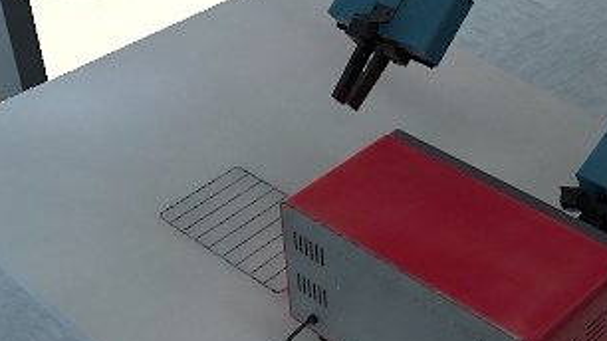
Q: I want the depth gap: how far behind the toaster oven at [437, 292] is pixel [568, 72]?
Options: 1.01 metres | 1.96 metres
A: 1.96 metres
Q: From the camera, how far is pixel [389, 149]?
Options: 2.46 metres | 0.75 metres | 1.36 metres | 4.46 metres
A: 1.36 metres
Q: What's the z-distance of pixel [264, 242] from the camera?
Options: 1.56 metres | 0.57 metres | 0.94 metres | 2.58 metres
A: 1.56 metres
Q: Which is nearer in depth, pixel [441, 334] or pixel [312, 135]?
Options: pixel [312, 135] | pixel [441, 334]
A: pixel [441, 334]
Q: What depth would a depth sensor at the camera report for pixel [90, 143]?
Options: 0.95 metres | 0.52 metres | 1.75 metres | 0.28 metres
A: 1.75 metres
